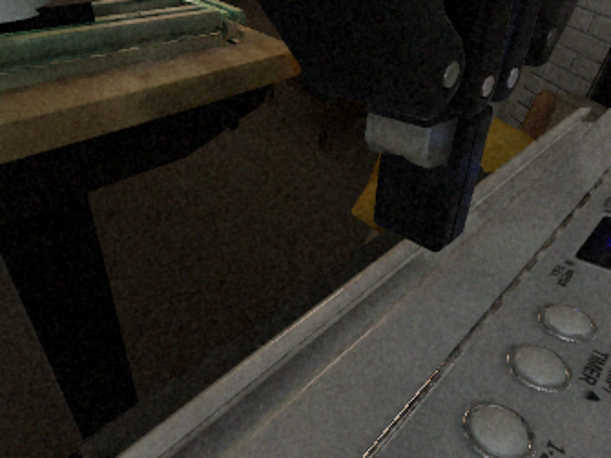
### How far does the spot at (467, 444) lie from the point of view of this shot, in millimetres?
104 mm

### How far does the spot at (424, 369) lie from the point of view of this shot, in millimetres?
123 mm

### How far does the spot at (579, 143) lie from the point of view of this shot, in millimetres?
254 mm

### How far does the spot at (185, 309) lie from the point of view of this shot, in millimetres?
1142 mm

